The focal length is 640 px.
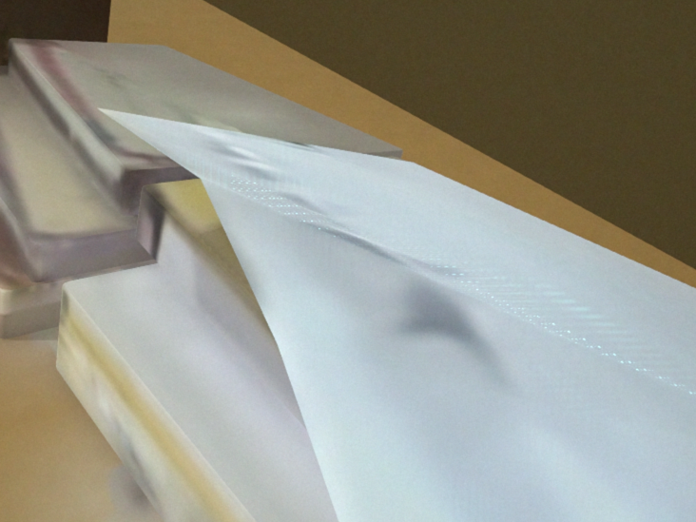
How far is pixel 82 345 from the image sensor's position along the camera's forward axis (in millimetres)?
215

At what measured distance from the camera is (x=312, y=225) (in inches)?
4.83

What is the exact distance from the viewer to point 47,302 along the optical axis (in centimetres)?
24.5

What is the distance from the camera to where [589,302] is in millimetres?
188

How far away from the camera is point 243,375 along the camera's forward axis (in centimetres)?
20.5

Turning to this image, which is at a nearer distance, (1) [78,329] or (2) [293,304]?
(2) [293,304]

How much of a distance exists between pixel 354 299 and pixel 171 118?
24.5 centimetres

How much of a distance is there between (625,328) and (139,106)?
252 millimetres

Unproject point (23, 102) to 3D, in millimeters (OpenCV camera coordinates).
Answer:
(-175, -85, 342)

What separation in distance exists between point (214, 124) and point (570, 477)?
0.902ft

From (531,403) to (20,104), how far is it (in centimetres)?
32.8

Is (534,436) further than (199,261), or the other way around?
(199,261)

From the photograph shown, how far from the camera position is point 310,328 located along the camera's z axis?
0.317 ft

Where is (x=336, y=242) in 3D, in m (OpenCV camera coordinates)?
(-0.002, -0.003, 0.119)

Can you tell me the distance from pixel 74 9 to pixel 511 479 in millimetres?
448

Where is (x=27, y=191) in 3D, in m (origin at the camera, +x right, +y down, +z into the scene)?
(-0.132, -0.029, 0.262)

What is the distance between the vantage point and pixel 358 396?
0.299ft

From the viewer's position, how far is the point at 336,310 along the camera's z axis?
0.103 meters

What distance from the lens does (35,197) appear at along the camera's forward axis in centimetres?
26.0

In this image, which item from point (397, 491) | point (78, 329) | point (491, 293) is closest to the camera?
point (397, 491)

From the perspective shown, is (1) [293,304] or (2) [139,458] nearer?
(1) [293,304]

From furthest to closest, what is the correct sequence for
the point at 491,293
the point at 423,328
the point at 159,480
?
the point at 159,480 > the point at 491,293 > the point at 423,328

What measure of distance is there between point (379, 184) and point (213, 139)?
2.68 inches
